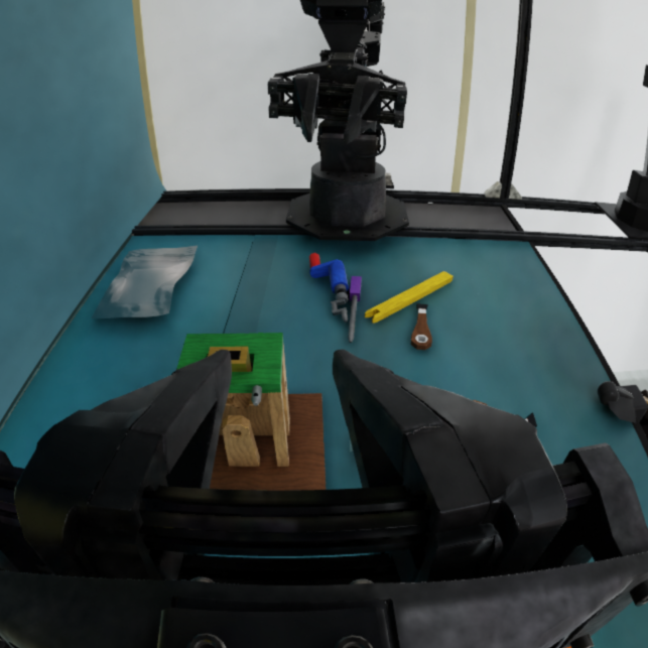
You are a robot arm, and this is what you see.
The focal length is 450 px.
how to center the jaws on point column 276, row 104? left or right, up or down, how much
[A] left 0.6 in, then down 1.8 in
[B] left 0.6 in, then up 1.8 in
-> [B] left 0.6 in, then up 1.8 in
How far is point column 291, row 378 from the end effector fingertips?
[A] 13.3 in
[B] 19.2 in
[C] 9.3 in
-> [A] 13.3 in
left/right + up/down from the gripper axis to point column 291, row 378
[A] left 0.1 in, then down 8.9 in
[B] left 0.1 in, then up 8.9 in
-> [A] left 0.1 in, then down 8.9 in
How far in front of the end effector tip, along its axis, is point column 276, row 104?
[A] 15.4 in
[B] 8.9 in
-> [A] 15.4 in
